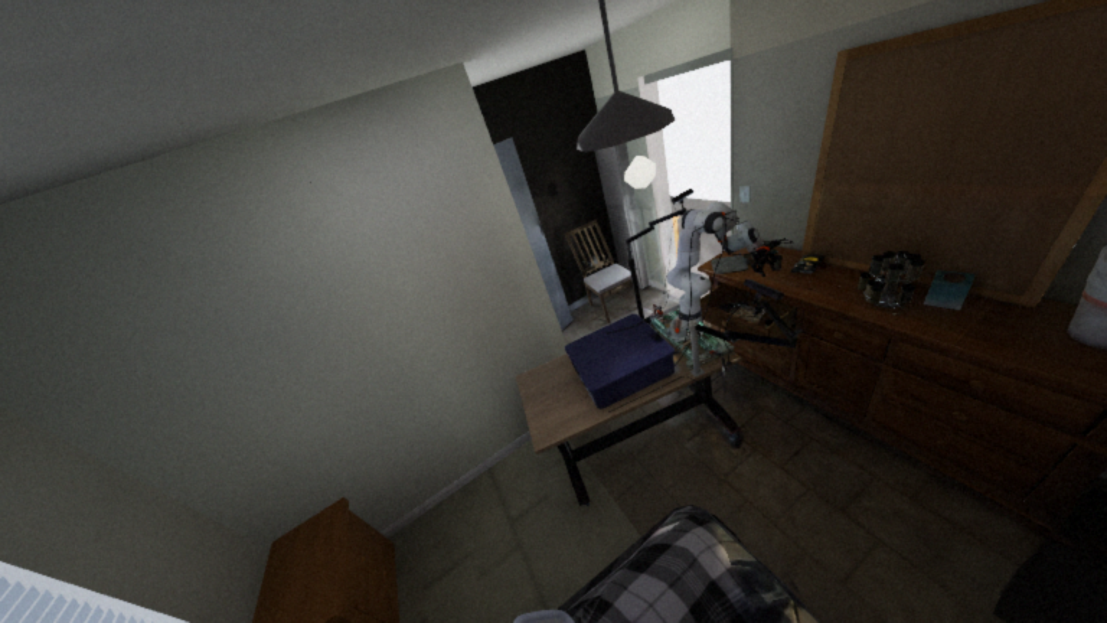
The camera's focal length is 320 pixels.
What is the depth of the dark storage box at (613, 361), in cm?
176.0
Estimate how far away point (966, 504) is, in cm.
158.4
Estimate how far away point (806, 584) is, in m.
1.52
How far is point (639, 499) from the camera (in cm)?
204.0
